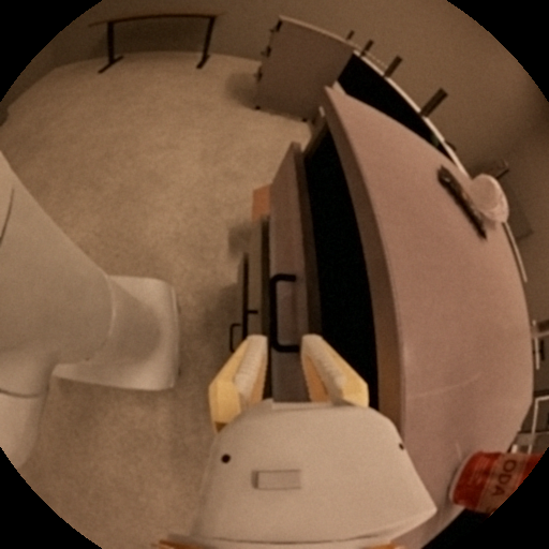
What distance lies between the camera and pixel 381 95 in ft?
3.45

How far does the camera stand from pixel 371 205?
15.7 cm

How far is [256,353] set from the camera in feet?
0.47

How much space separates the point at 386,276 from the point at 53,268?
0.813 feet

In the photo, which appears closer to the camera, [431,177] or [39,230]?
[39,230]

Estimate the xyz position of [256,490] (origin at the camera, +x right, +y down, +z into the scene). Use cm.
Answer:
(-0.4, 5.5, 3.7)

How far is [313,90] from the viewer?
1.36m

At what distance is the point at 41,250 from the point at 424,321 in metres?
0.28

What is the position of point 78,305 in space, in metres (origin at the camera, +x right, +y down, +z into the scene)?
(-0.186, 0.029, 0.153)

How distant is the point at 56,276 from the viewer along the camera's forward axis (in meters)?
0.12

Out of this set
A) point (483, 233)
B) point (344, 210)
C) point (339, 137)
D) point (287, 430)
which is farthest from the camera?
point (344, 210)

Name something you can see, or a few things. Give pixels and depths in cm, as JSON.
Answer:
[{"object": "black snack bar", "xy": [454, 190], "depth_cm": 23.1}, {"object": "white plastic bottle", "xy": [488, 189], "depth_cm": 23.4}]

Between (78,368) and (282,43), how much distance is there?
2.08 metres

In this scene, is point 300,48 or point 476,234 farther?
point 300,48

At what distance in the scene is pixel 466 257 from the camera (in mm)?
194

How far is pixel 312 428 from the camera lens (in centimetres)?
5.4

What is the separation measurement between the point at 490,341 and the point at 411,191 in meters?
0.20

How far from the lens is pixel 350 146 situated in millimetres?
184
